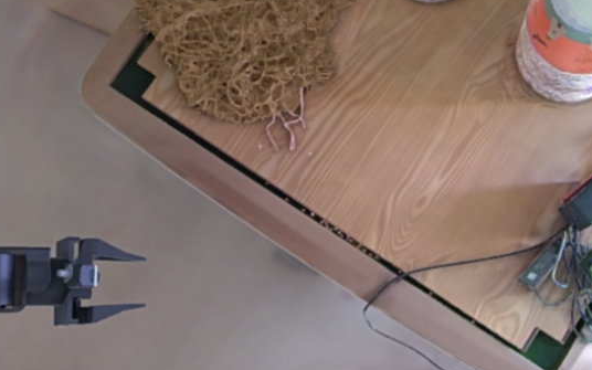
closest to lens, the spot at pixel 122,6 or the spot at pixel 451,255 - the spot at pixel 451,255
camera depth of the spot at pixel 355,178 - 5 ft
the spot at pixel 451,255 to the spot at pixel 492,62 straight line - 1 ft
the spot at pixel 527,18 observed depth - 5 ft
